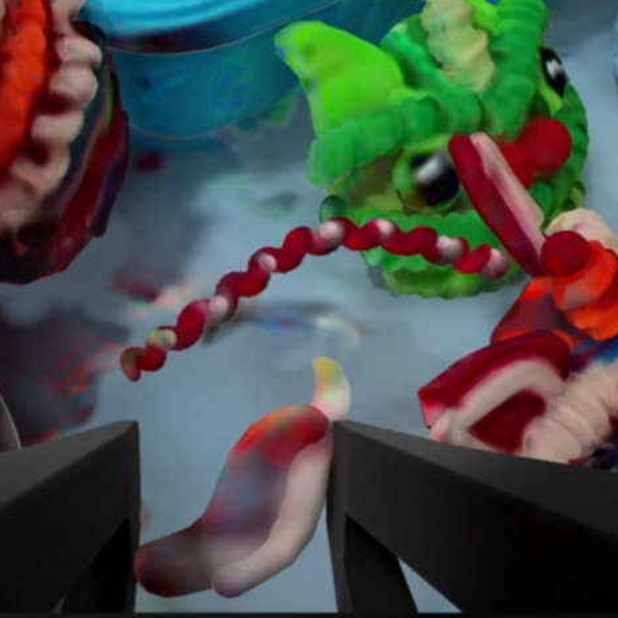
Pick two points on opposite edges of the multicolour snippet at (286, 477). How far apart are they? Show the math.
Physical size ≈ 3.1 cm
Edge pixels: (177, 596), (347, 412)
Size in pixels = sqrt((347 - 177)^2 + (596 - 412)^2) = 251 px
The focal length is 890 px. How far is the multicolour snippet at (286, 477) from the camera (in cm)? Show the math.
Depth = focal length * physical size / size in pixels = 890 * 3.1 / 251 = 11.0 cm
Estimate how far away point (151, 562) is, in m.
0.106
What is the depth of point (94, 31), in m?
0.233
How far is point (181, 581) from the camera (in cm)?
10.6
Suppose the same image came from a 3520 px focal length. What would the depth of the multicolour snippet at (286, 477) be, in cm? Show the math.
Depth = focal length * physical size / size in pixels = 3520 * 3.1 / 251 = 43.5 cm
